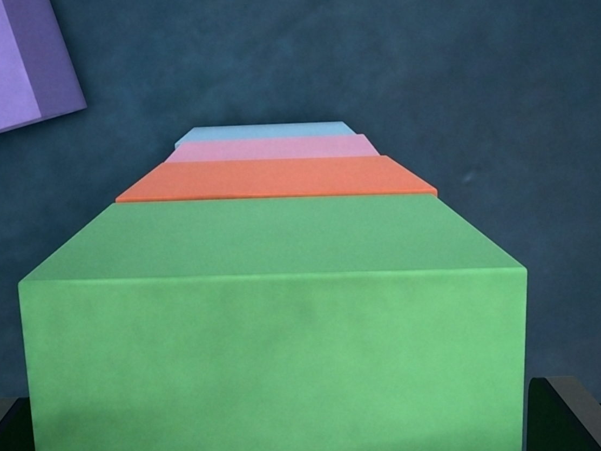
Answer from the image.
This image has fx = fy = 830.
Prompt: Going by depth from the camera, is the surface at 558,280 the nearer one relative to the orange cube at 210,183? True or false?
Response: False.

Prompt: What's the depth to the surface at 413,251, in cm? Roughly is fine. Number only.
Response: 13

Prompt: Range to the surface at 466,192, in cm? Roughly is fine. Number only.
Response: 39

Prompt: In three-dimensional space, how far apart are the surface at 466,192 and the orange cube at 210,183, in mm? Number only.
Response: 216

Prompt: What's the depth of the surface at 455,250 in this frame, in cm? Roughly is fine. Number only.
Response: 13

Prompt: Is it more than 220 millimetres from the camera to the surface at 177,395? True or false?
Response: False.

